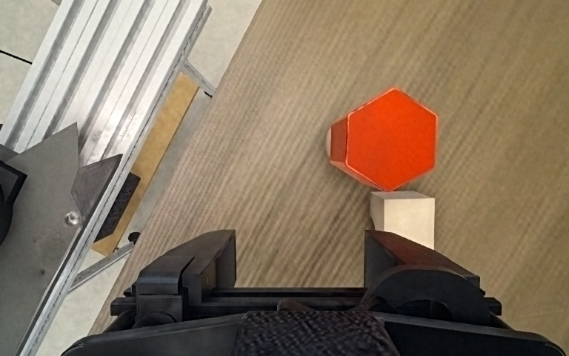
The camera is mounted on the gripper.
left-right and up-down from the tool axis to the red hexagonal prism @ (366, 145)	right by 29mm, up by 45mm
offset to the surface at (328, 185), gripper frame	right by 24mm, up by 21mm, forward by 81mm
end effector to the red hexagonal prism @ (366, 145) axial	8mm
